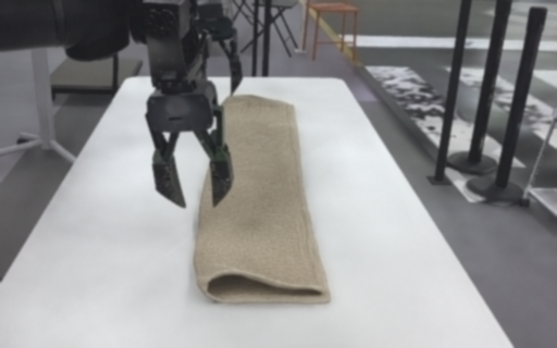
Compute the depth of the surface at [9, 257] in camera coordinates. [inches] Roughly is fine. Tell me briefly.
Along the camera's viewing axis, the surface at [9, 257] is 88 inches out.

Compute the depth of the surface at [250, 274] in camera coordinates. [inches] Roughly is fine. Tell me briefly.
Along the camera's viewing axis, the surface at [250, 274] is 28 inches out.

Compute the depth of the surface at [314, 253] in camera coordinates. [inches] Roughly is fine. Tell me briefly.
Along the camera's viewing axis, the surface at [314, 253] is 32 inches out.

